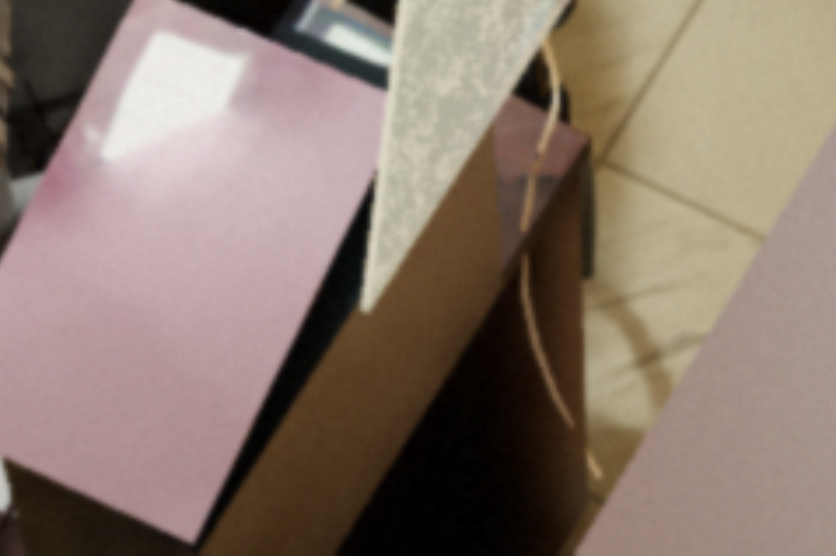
Check the length of the pink rectangular panel. Answer: 0.4 meters.
Give your best guess for how wide the pink rectangular panel is. Answer: 0.2 meters.
Camera distance of the pink rectangular panel? Answer: 4.2 meters.
